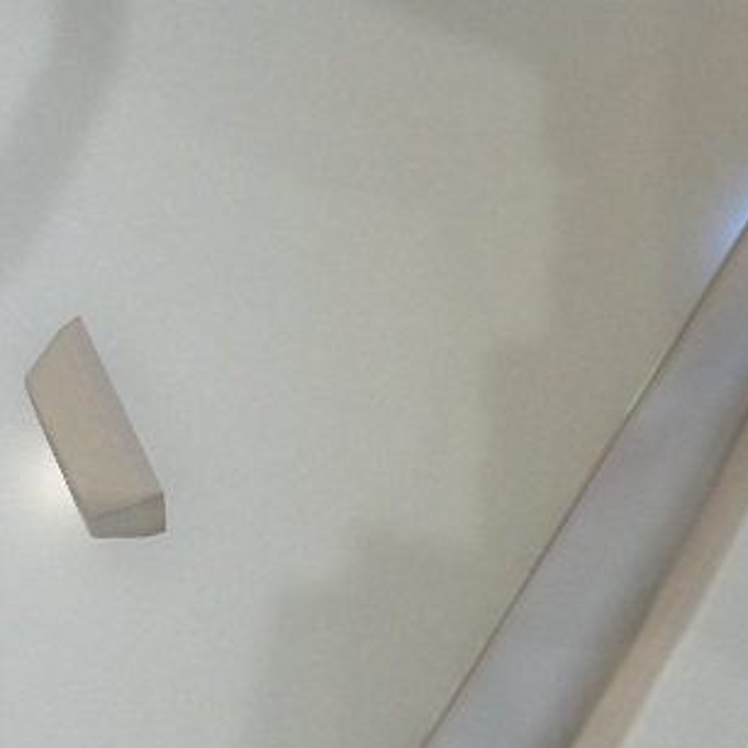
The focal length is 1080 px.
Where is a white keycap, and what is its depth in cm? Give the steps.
Position in the image: (93, 476)
Edge pixels: (47, 346), (138, 538)
Apparent span = sqrt((138 - 47)^2 + (538 - 346)^2) = 212 px
Physical span ≈ 2.5 cm
Distance = focal length * physical span / apparent span = 1080 * 2.5 / 212 = 12.7 cm
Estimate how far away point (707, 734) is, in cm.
11.8
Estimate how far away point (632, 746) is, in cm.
11.5
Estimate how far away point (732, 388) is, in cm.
15.3
